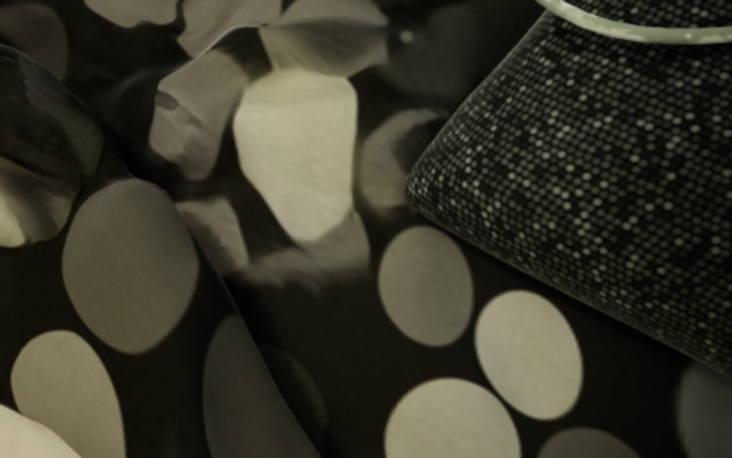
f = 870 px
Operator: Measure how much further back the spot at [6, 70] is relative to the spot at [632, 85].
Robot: ~10.1 centimetres.
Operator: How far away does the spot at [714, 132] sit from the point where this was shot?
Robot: ~44.0 centimetres.
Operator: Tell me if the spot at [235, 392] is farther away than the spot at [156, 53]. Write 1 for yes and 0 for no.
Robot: 0
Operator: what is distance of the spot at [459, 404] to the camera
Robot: ~55.7 centimetres.
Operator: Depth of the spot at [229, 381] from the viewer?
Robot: ~50.0 centimetres.
